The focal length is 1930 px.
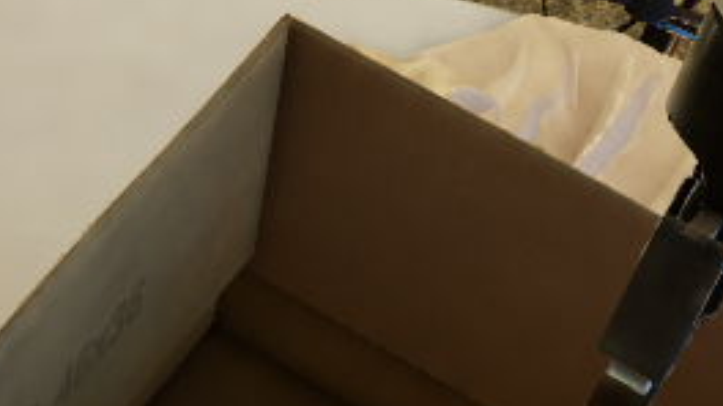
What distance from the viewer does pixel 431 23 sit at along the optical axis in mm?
1325

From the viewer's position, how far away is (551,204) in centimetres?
91.8

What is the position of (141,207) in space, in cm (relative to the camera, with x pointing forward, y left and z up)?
(85.3, 9.7, -0.2)

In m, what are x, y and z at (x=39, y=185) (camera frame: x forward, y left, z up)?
(1.167, 0.194, 0.011)

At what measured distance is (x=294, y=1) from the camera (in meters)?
1.31

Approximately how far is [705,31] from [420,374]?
1.318 ft

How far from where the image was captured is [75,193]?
1169 mm

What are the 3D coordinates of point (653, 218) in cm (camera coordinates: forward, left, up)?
(89.4, -13.6, -0.7)

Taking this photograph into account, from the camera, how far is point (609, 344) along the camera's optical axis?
696 mm

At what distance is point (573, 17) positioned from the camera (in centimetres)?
243.1

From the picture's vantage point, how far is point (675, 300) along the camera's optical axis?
68.1cm

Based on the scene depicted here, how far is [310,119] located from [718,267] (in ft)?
1.09

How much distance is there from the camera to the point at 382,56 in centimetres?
127.4

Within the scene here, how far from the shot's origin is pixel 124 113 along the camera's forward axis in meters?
1.22
